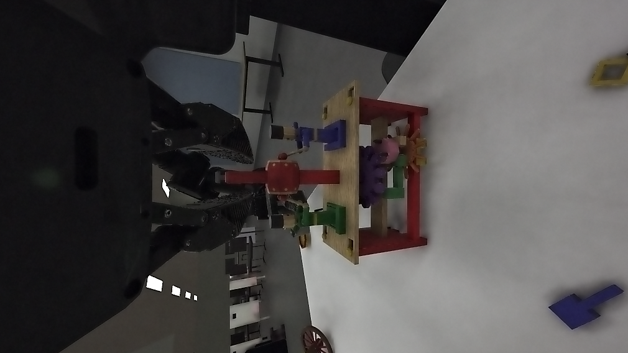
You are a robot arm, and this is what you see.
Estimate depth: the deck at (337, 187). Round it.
about 25 cm

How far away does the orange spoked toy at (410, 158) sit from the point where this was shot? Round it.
about 24 cm

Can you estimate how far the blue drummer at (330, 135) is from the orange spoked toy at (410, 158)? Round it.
about 10 cm

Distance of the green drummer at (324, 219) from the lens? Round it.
about 24 cm

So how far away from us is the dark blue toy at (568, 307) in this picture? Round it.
about 15 cm

